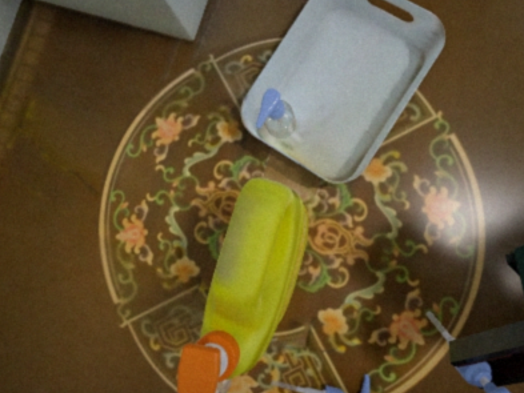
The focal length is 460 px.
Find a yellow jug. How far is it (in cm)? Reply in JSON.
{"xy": [263, 236], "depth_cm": 29.8}
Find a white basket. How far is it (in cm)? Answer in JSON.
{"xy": [335, 88], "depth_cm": 53.7}
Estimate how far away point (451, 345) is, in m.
0.336
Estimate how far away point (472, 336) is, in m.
0.328
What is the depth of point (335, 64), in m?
0.541
